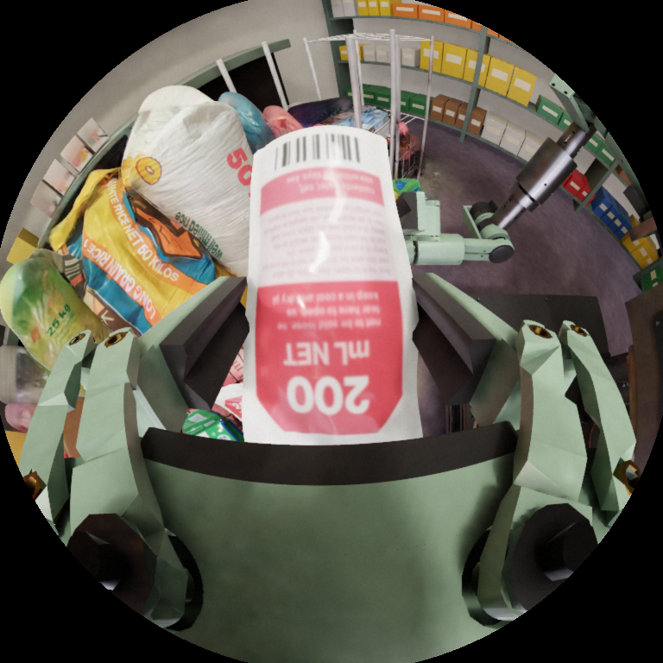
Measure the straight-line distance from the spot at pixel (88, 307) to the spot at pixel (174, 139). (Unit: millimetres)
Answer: 379
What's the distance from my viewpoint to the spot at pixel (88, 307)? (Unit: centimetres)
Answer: 30.7
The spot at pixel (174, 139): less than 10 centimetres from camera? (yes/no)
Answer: no
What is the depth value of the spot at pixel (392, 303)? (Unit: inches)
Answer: 3.2
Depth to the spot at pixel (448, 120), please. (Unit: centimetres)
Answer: 98.7
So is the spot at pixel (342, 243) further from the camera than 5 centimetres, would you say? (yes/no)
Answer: yes
